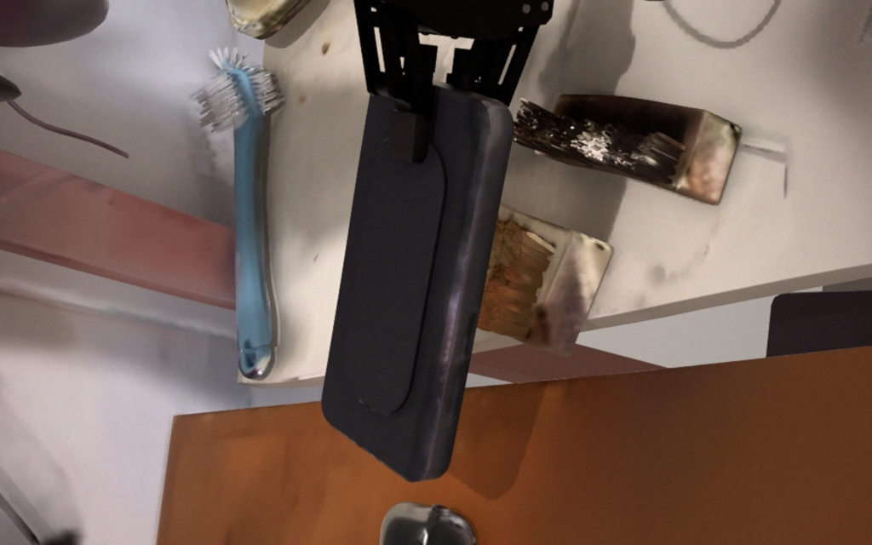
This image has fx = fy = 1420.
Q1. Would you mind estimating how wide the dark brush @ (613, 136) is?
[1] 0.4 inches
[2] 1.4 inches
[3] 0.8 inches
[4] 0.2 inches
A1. 2

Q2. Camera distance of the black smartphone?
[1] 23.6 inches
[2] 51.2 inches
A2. 1

